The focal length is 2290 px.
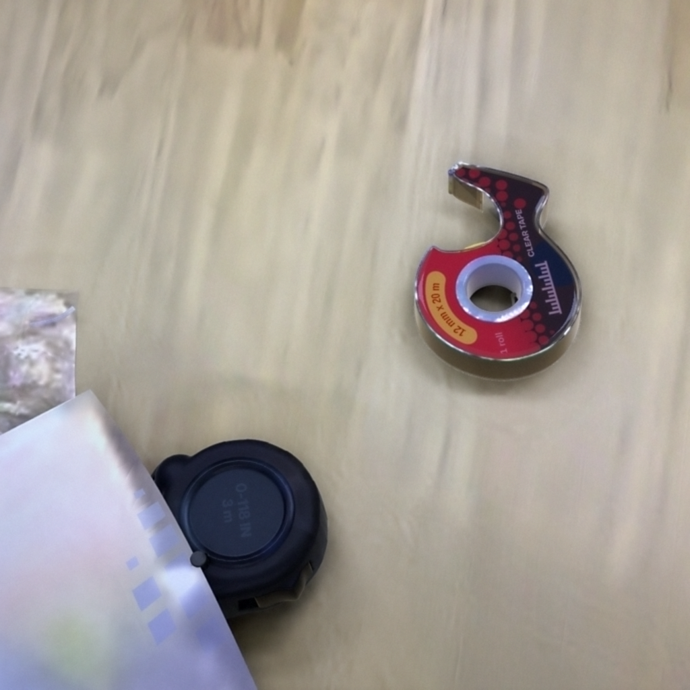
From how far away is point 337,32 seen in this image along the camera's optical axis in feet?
3.152

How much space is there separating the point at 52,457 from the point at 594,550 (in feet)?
0.662

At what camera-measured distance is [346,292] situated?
90.2cm

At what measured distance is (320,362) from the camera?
88.8 cm

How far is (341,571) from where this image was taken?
84.7cm

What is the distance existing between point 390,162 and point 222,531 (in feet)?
0.619

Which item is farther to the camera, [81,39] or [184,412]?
[81,39]

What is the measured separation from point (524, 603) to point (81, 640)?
0.162 metres

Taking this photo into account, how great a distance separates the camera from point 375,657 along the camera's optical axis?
83.0 cm

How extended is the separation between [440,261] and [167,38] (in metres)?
0.165

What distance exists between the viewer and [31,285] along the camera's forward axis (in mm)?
910

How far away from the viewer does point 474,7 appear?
96.4 centimetres

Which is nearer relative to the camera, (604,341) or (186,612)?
(186,612)

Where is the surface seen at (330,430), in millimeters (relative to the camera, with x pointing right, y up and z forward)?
(-6, -33, 874)

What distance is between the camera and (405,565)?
0.847m

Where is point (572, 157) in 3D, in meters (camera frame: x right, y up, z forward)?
(0.092, 0.076, 0.927)

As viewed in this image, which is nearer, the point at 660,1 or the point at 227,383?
the point at 227,383
